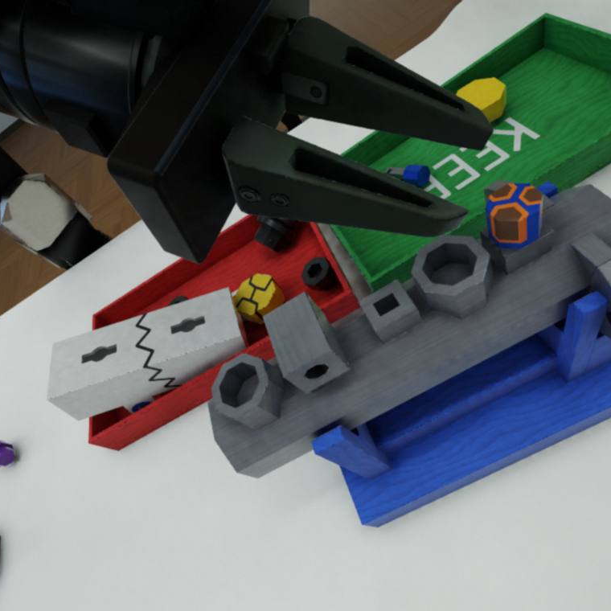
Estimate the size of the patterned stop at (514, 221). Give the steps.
Actual size ≈ 2.2 cm
Edges: (514, 183), (514, 248)
Size in pixels = 248 - 183 = 65 px
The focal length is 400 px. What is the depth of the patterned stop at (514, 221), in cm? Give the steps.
Distance = focal length * actual size / size in pixels = 400 * 2.2 / 65 = 13.5 cm
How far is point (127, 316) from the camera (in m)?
0.43
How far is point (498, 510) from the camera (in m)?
0.21
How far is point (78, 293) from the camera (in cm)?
51.3
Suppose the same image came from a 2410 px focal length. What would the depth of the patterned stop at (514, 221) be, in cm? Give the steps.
Distance = focal length * actual size / size in pixels = 2410 * 2.2 / 65 = 81.6 cm
